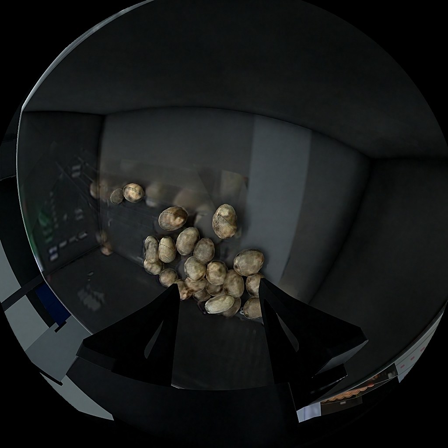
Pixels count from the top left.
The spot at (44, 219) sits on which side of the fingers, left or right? For the spot at (44, 219), it's left.
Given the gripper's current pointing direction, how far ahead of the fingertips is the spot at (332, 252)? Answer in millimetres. Roughly 119 millimetres ahead of the tips.
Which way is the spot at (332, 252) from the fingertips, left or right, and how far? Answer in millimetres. Something like 205 millimetres to the right.
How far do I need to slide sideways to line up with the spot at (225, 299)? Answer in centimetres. Just about 1.0 centimetres to the right.
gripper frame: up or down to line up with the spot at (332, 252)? Move down.
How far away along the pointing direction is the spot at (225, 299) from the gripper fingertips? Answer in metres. 0.114 metres along the approach axis.
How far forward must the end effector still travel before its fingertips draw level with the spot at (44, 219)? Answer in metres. I'd say 0.121 metres.
